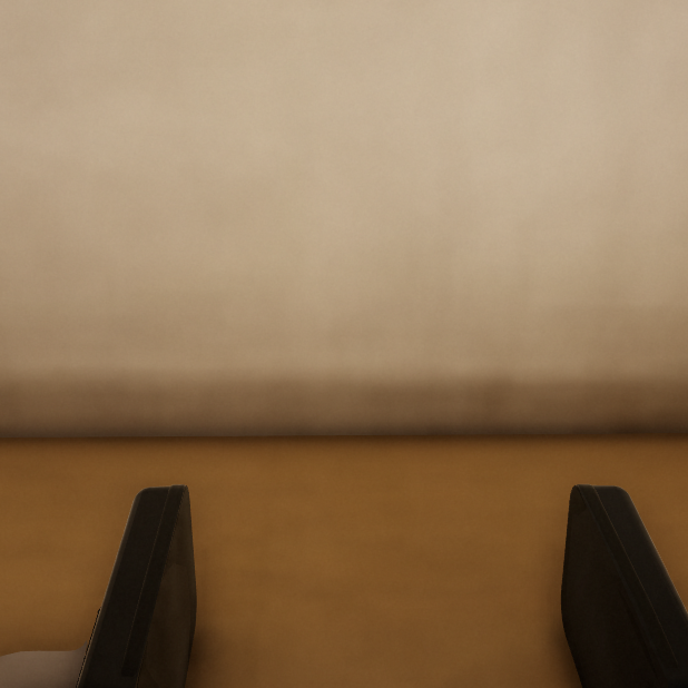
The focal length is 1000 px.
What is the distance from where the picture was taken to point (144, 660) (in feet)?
0.32

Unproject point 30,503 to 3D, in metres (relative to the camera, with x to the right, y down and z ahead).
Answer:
(-0.050, 0.026, 0.161)

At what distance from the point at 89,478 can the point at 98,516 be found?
12 mm

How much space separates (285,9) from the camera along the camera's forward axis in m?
0.15

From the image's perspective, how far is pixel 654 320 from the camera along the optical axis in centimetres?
17.4

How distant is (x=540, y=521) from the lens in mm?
158

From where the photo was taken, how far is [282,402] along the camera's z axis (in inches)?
7.04

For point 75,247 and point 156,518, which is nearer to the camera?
point 156,518

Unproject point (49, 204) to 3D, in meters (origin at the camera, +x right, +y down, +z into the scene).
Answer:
(-0.048, -0.023, 0.163)

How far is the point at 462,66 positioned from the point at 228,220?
45mm

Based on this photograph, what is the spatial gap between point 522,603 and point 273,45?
0.296 feet

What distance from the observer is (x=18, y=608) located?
13.8 centimetres

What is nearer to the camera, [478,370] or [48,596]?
[48,596]

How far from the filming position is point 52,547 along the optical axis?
150 mm

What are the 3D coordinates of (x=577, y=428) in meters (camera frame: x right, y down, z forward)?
(0.042, 0.015, 0.183)

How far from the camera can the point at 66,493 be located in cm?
16.4

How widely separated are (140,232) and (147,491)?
0.185ft

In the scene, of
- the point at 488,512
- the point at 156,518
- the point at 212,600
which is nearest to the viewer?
the point at 156,518

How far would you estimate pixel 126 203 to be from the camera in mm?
163

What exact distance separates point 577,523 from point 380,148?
2.68 inches

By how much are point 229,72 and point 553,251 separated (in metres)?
0.06

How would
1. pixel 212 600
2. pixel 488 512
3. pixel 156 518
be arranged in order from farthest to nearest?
pixel 488 512 → pixel 212 600 → pixel 156 518
